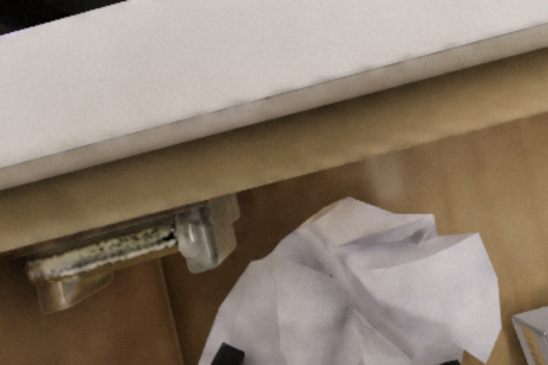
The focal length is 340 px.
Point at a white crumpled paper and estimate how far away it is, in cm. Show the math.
Location: (344, 280)
Opposite edges: (209, 333), (498, 333)
Apparent span = 498 - 209 = 289 px
True span ~ 7.0 cm
Distance from the camera = focal length * true span / apparent span = 340 * 7.0 / 289 = 8.2 cm
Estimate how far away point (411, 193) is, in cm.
15.0
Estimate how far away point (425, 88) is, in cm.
6.8
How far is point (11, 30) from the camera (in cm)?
23.4
